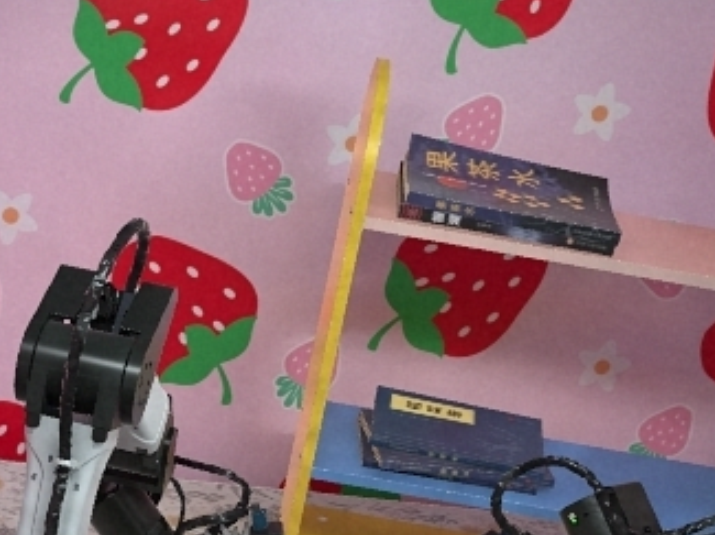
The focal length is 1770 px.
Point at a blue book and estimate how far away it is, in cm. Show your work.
Position in the image: (480, 428)
Opposite edges: (372, 415), (542, 448)
Size in the image = √((542 - 372)² + (448 - 415)²) = 173 px
Physical size ≈ 18.0 cm
Distance = focal length × physical size / size in the image = 1770 × 18.0 / 173 = 184.2 cm
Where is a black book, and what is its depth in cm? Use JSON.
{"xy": [471, 223], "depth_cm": 168.8}
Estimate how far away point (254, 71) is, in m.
1.926
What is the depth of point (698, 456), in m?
2.151
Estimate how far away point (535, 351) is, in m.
2.085
